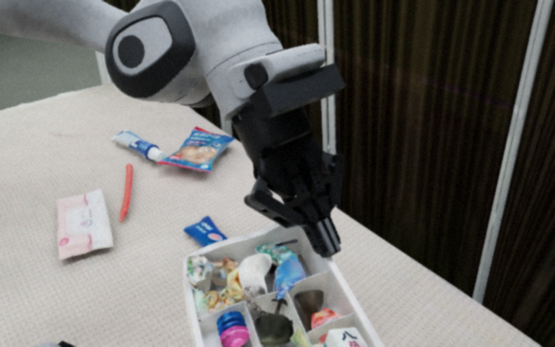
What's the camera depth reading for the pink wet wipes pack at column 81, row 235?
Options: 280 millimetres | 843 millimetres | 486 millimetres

843 millimetres

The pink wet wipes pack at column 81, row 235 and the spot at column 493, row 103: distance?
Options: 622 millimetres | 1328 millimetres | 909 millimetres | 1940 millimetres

909 millimetres

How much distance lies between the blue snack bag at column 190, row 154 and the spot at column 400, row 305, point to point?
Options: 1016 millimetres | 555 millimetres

555 millimetres

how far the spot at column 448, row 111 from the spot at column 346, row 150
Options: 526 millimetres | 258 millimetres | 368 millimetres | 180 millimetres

368 millimetres

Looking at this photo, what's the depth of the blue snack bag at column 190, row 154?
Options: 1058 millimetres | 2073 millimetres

1058 millimetres

